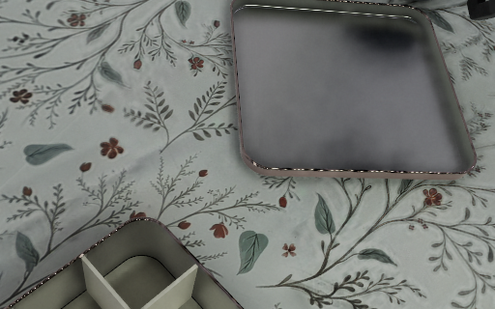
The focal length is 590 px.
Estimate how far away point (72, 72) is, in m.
0.46
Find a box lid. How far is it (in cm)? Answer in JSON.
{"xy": [391, 94], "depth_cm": 50.5}
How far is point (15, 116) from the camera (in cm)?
43.3
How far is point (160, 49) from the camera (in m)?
0.49
